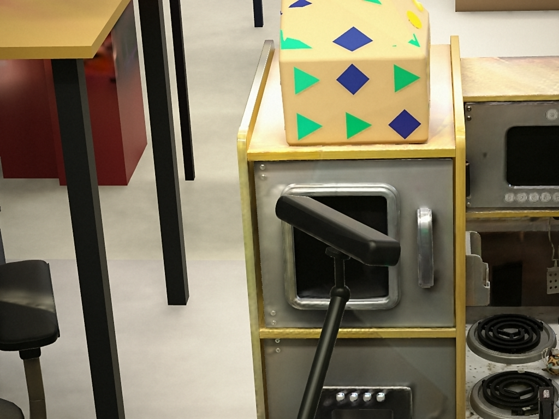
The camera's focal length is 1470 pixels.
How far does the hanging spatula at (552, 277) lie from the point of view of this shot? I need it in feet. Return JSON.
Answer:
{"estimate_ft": 7.3}
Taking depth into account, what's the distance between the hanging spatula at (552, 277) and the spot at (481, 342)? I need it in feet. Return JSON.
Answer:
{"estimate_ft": 0.5}
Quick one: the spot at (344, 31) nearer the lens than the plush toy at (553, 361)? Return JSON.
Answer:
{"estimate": true}
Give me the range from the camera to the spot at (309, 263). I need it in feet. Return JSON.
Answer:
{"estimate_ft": 6.2}
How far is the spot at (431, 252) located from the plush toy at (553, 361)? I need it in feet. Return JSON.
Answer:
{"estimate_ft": 1.3}
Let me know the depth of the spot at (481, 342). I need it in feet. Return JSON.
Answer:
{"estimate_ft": 7.3}
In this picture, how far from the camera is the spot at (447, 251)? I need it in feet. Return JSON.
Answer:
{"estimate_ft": 6.1}
